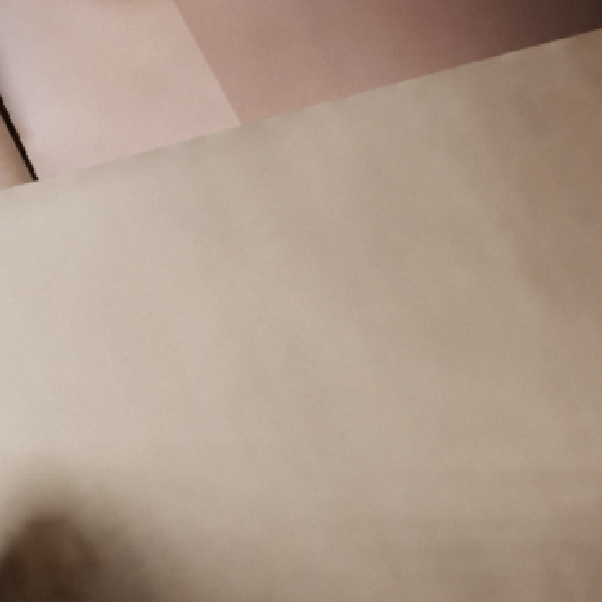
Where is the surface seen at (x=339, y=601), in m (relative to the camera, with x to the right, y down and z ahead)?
(0.002, 0.019, 0.095)

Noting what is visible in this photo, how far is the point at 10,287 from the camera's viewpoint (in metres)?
0.108

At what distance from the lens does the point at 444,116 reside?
11.4 centimetres

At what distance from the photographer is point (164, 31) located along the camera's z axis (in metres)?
0.461

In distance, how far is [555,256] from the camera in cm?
10.7

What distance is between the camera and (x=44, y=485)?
10.0cm

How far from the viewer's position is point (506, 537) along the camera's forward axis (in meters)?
0.096

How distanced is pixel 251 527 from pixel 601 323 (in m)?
0.029

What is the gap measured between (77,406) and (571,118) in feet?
0.143

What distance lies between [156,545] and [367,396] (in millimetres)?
18

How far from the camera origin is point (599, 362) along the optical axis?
10.2cm

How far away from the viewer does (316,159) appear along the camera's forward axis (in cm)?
11.2

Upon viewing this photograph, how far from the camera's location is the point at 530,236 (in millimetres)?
108

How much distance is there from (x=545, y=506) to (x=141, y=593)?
2.7 cm

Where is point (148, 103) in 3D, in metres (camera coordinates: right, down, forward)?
(-0.047, -0.060, 0.450)

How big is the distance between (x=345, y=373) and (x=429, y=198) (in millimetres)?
16

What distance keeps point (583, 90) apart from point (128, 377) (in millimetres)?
42

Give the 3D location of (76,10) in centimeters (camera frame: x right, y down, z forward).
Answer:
(-7.1, -9.2, 46.5)
